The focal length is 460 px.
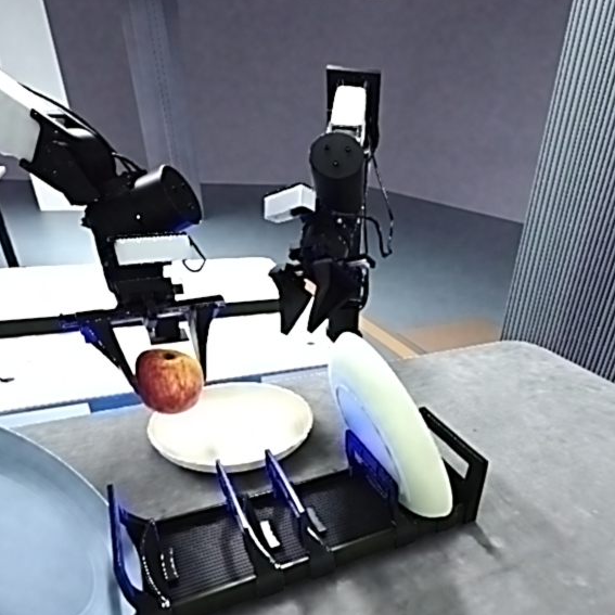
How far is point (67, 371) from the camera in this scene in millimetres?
783

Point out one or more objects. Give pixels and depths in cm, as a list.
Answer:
- green plate (398, 452): 34.1 cm
- black plate rack (324, 527): 40.5 cm

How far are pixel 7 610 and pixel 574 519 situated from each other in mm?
495

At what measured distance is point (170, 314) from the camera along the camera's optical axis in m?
0.576

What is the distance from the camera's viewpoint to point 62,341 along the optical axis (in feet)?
2.938

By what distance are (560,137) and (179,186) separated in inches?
64.33

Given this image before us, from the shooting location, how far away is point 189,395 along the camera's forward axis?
0.530 metres

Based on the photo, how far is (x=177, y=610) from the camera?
325 millimetres

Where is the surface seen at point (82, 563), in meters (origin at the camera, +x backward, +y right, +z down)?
(-0.363, -0.178, 0.218)

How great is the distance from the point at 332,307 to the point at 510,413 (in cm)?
31.4

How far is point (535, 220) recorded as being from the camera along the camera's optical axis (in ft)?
6.068

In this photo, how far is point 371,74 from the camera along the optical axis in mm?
846

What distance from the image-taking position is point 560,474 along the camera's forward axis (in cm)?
49.0

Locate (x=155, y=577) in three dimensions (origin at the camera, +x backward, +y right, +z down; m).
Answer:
(-0.351, -0.120, 0.228)
